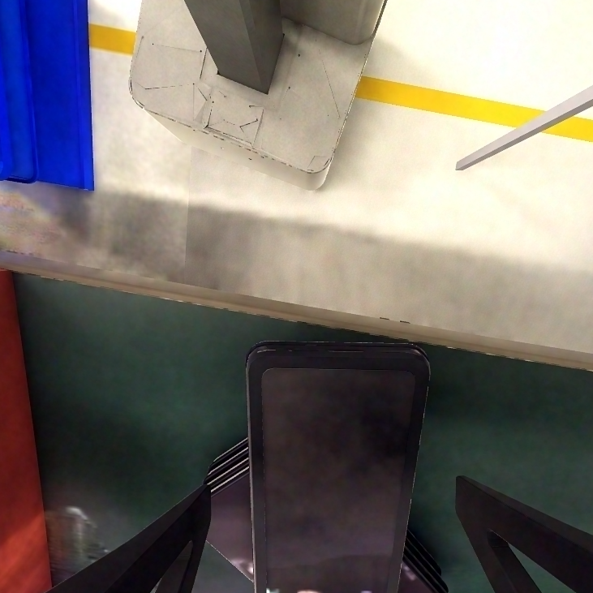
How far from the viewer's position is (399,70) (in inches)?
29.42

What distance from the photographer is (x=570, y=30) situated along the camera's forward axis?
71.1 cm

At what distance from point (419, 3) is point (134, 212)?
1109 millimetres

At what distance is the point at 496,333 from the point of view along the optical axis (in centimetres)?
91.3

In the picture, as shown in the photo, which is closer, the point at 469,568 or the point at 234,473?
the point at 234,473

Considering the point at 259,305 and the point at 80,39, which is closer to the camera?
the point at 259,305

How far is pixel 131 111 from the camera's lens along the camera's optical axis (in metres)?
0.797

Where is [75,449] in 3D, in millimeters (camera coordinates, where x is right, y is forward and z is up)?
(-143, 156, -100)

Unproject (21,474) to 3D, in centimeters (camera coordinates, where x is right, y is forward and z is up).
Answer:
(-17.0, 14.9, -11.1)

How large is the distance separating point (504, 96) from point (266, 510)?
3.883 ft

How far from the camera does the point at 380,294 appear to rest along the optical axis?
897mm

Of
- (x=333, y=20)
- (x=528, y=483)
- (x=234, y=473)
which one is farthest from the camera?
(x=333, y=20)

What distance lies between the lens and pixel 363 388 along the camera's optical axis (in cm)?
9.3

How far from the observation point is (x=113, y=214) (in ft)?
2.845

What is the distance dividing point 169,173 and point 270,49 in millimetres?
518

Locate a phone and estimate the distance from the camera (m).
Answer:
(356, 428), 0.097 m

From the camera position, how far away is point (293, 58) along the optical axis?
54.5cm

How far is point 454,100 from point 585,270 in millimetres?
774
